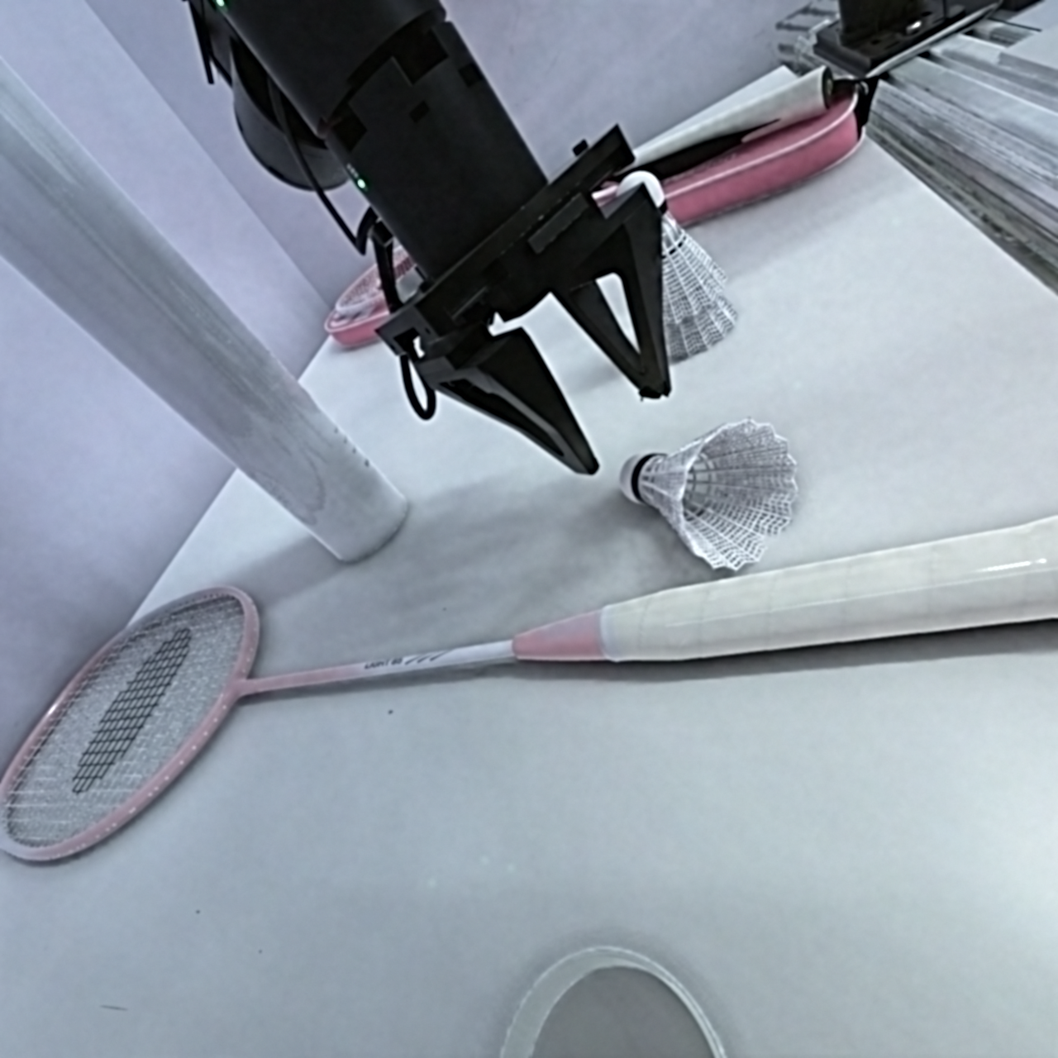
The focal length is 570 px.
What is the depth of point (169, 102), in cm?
79.5
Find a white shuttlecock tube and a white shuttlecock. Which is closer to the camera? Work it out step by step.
White shuttlecock tube: at (92, 258), depth ~ 26.6 cm
White shuttlecock: at (667, 472), depth ~ 23.7 cm
Depths: 23.7 < 26.6
Closer: white shuttlecock
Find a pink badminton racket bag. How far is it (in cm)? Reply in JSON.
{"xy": [768, 157], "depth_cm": 43.4}
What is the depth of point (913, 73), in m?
0.453
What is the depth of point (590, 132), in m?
0.779
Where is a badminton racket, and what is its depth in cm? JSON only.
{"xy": [841, 595], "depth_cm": 18.4}
